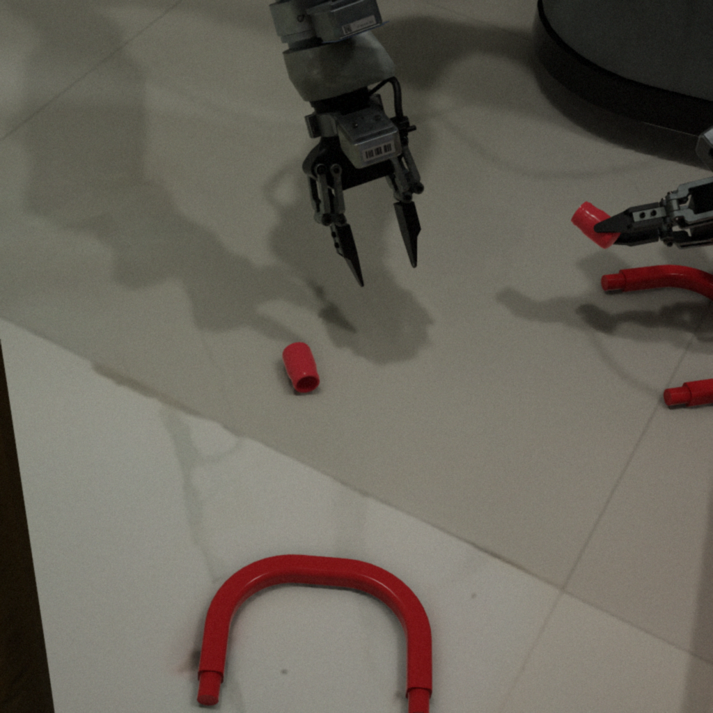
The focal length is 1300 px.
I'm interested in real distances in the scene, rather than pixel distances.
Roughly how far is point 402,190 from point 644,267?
318mm

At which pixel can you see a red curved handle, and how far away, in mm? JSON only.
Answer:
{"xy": [228, 593], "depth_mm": 1012}

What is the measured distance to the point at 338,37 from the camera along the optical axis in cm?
101.4

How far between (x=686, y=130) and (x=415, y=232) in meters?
0.45

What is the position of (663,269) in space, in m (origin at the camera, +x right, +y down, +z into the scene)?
(0.312, -0.088, 1.325)

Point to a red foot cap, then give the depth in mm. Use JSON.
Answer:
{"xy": [582, 215], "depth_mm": 1197}

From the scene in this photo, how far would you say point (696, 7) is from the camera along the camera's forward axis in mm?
1347

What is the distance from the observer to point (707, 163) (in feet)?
4.00

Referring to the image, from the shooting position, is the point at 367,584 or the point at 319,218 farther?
the point at 319,218

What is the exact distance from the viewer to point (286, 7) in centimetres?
106.4

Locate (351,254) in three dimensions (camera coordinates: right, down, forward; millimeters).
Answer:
(-5, -89, 1142)

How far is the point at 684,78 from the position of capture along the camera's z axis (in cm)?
140.6

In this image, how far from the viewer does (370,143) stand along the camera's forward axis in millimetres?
1051

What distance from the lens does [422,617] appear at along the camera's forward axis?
3.328 ft

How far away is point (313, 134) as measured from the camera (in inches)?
43.77

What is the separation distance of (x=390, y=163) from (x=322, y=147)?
0.207 ft

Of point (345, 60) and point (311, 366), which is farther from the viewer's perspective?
point (311, 366)

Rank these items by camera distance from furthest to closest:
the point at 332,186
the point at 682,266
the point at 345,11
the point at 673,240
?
the point at 682,266, the point at 673,240, the point at 332,186, the point at 345,11

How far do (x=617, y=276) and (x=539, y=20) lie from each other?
368 millimetres
